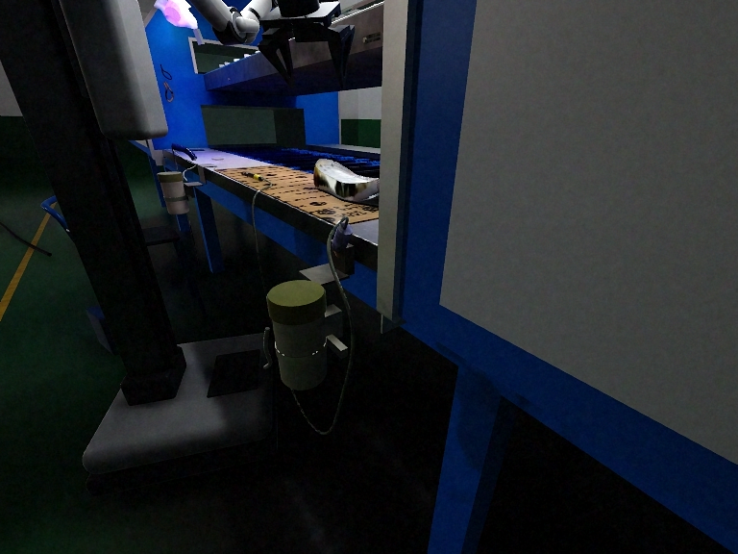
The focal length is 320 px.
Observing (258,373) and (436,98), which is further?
(258,373)

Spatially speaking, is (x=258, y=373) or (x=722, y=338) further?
(x=258, y=373)

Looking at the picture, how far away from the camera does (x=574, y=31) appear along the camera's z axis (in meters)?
0.163

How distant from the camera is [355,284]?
0.748 m

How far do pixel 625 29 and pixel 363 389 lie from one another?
4.216 feet

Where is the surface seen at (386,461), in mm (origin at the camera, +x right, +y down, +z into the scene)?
(56, 584, 1019)

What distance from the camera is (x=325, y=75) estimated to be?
119.0 centimetres

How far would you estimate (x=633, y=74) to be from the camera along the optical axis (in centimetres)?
14.9

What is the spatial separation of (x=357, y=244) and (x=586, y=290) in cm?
32.4

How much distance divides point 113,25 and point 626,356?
911mm

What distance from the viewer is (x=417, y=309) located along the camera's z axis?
33.4cm

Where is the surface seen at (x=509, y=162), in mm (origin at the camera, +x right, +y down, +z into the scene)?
(90, -74, 206)

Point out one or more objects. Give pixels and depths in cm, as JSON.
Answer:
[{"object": "thin flexible tube", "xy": [338, 285], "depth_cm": 34.6}, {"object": "cylindrical container", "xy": [311, 323], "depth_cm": 40.9}, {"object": "shoe sole", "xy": [338, 174], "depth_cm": 75.5}]

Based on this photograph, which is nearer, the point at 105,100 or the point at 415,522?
the point at 105,100

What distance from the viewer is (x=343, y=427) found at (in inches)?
44.48

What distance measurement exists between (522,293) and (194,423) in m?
0.986

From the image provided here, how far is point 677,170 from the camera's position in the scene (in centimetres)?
14.6

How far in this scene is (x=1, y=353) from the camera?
1.462 m
